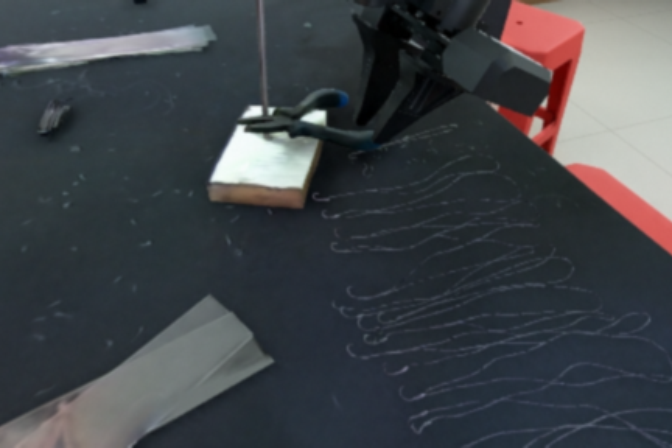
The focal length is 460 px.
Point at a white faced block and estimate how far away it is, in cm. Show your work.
Location: (282, 170)
Opposite edges: (216, 160), (310, 177)
Apparent size = sqrt((310 - 216)^2 + (177 - 160)^2) = 96 px
Real size ≈ 7.1 cm
Depth = focal length * real size / apparent size = 460 * 7.1 / 96 = 34.0 cm
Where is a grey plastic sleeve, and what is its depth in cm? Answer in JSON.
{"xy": [184, 322], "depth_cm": 26.6}
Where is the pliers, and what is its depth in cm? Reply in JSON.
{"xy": [329, 134], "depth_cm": 35.4}
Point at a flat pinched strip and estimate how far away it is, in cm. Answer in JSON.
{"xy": [153, 386], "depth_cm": 23.9}
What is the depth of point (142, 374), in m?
0.244
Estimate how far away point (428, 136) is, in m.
0.394
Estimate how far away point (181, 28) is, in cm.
53.5
